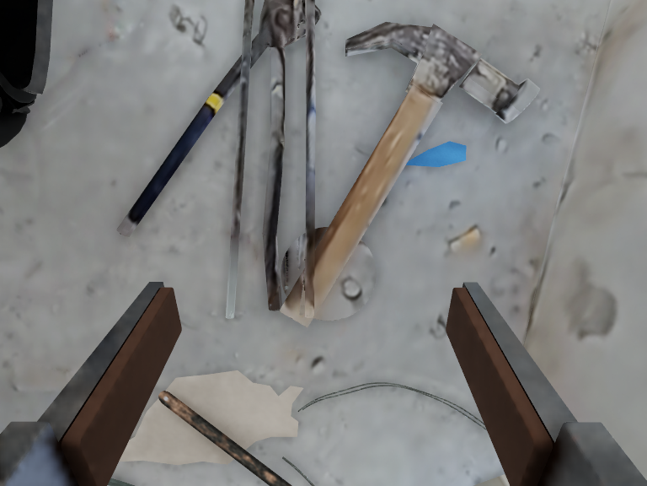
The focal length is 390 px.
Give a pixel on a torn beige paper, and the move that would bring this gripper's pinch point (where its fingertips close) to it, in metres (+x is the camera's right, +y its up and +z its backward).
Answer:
[232, 416], offset (-0.078, -0.134, -0.238)

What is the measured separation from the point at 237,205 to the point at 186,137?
0.067 m

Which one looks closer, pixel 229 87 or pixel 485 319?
pixel 485 319

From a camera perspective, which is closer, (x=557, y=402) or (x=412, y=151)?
(x=557, y=402)

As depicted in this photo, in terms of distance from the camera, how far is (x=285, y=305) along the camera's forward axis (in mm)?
311

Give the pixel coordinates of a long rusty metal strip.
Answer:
(212, 434)

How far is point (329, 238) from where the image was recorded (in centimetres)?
30.4

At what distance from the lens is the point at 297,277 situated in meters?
0.329

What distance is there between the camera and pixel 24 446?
0.191ft

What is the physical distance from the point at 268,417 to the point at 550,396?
1.034 ft

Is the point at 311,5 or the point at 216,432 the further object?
the point at 216,432

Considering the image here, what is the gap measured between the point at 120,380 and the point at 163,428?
12.58 inches

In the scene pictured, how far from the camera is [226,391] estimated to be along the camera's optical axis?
34.4 centimetres

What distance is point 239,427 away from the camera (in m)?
0.349

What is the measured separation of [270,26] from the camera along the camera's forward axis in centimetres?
28.4

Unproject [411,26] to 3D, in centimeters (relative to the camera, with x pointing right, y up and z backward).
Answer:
(6.5, 15.9, -29.0)

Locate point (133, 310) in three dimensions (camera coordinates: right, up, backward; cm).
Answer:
(-4.6, -1.6, -9.5)

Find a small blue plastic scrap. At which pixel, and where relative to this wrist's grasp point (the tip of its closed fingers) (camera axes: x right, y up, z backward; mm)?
(455,151), offset (109, 91, -208)

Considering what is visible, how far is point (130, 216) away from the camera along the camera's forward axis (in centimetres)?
31.5

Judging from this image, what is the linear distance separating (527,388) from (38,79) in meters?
0.240

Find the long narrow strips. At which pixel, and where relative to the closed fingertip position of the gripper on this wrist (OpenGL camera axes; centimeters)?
[307,302], offset (-0.8, -2.5, -17.4)
